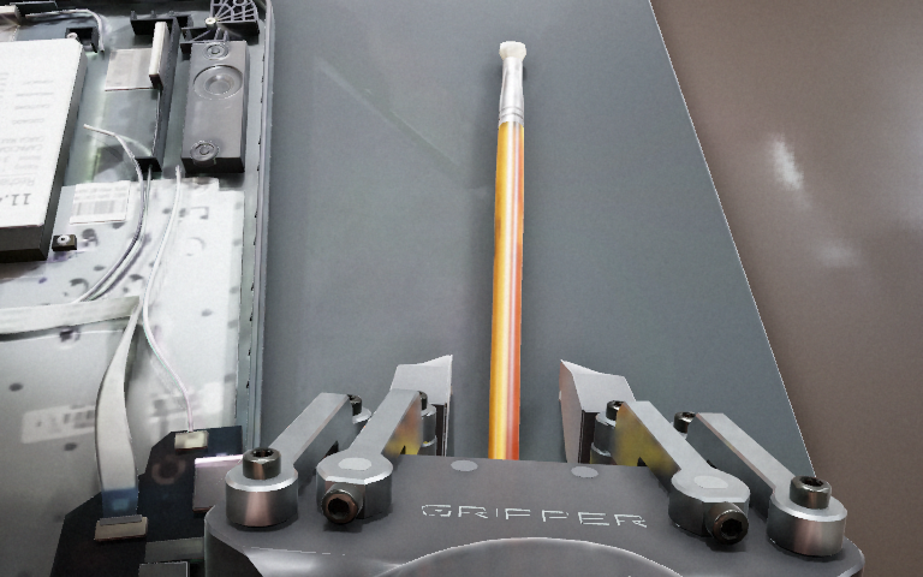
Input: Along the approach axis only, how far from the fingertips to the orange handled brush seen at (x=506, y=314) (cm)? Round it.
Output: 1 cm
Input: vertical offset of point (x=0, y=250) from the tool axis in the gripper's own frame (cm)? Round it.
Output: 3 cm up
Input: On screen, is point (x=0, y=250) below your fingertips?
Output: no
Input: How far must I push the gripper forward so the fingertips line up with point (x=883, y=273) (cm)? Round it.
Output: 4 cm
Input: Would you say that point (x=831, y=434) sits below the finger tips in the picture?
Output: yes
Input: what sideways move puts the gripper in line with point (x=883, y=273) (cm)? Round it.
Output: 12 cm to the right
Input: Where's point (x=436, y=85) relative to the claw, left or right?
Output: left
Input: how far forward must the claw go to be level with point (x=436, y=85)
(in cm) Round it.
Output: 9 cm
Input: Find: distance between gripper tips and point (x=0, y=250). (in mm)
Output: 149 mm
